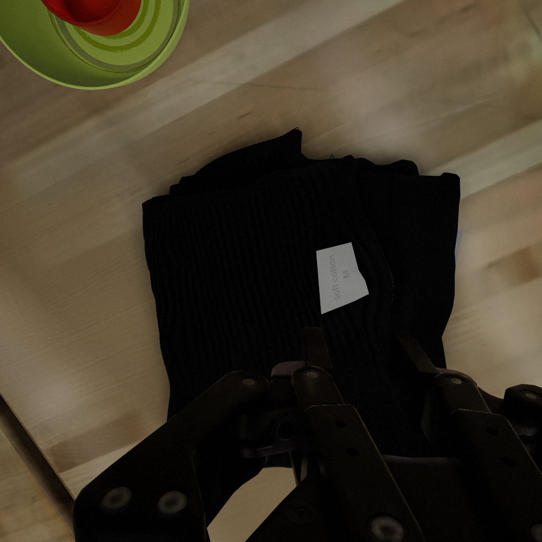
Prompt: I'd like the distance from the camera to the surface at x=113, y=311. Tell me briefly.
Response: That's 13 inches.

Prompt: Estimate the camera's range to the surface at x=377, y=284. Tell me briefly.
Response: 10 inches.

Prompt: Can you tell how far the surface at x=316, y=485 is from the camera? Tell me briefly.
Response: Its depth is about 3 inches.

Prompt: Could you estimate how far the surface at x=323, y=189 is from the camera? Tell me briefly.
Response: Roughly 10 inches.

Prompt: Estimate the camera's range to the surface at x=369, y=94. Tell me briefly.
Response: The depth is 11 inches.

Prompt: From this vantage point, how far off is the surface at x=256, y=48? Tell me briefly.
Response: Maybe 11 inches.

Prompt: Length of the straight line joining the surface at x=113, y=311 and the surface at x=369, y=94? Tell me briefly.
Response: About 10 inches apart.

